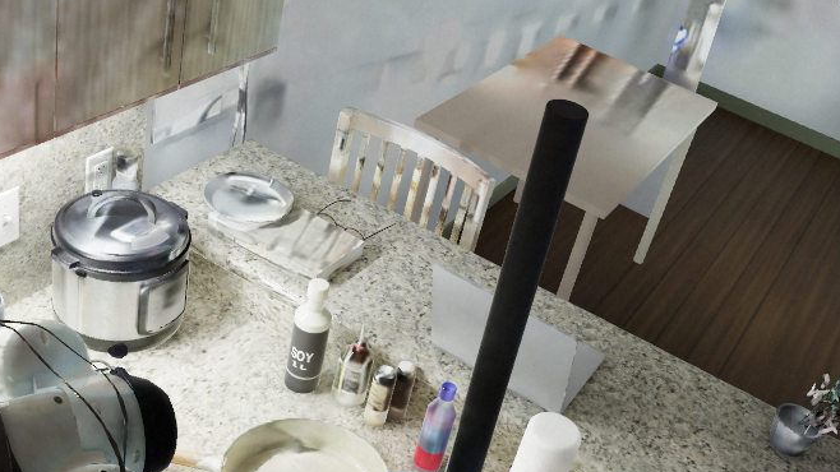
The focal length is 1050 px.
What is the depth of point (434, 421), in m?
1.804
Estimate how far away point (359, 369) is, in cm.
191.8
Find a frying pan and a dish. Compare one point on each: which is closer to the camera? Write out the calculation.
Frying pan: pixel (271, 459), depth ~ 181.3 cm
Dish: pixel (244, 193), depth ~ 219.1 cm
Depths: 181.3 < 219.1
Closer: frying pan
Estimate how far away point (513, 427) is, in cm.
187.4
